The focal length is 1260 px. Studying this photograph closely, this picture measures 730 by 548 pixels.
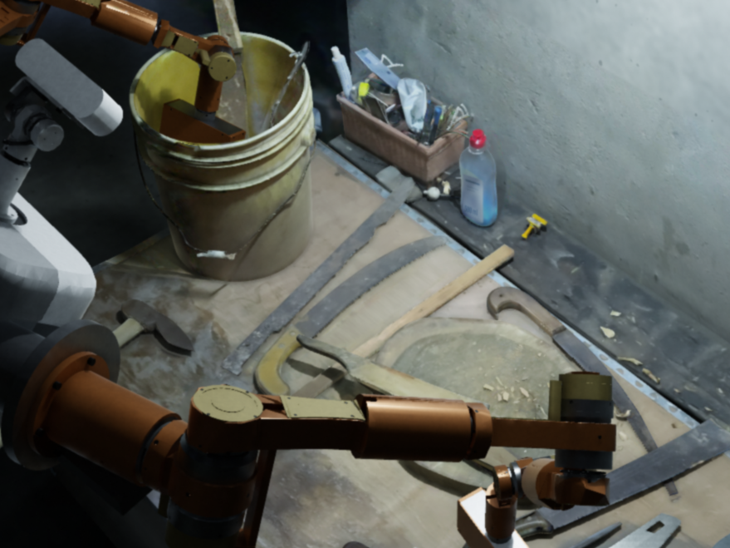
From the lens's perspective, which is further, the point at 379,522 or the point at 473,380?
the point at 473,380

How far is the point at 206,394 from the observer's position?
126.1cm

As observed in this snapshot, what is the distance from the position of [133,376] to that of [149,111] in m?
0.485

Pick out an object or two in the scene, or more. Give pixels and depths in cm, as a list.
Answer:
- long flat metal strip [266, 326]: 234.0 cm
- yellow handled pruning saw [353, 288]: 239.4 cm
- long wooden stick [466, 282]: 238.5 cm
- dark machete [718, 442]: 211.8 cm

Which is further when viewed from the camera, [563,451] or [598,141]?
[598,141]

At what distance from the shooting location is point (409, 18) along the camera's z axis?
2.522 metres

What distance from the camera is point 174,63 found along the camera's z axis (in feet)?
7.701

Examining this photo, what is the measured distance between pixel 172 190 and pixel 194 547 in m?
1.107

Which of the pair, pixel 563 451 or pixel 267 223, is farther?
pixel 267 223

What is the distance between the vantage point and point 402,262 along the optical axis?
243.8 centimetres

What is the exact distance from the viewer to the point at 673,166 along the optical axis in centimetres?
214.2

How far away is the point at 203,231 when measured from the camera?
2327mm

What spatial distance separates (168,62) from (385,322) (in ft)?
2.061

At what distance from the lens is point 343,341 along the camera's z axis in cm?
231.8

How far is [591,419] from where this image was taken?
4.468ft

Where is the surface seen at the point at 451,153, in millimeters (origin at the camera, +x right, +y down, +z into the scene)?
(178, -248, 2574)

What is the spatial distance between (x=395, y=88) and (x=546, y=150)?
357mm

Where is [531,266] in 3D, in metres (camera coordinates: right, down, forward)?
(0.325, -0.014, 2.437)
